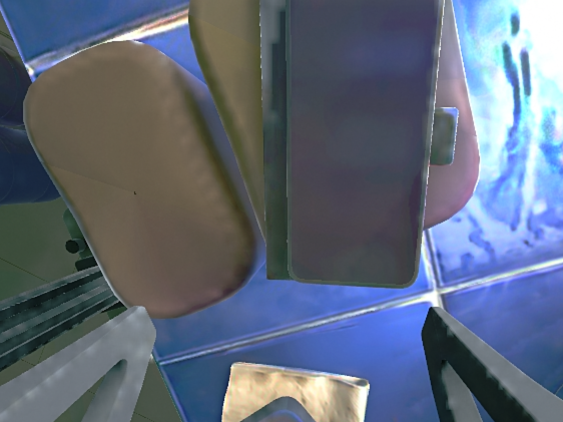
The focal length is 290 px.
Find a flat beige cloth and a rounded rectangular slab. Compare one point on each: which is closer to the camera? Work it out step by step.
Flat beige cloth: pixel (250, 380), depth ≈ 29.9 cm
Rounded rectangular slab: pixel (359, 136), depth ≈ 14.5 cm
Depths: 14.5 < 29.9
Closer to the camera: rounded rectangular slab
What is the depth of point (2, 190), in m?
0.79
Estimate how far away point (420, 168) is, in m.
0.14
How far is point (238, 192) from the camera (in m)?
0.21
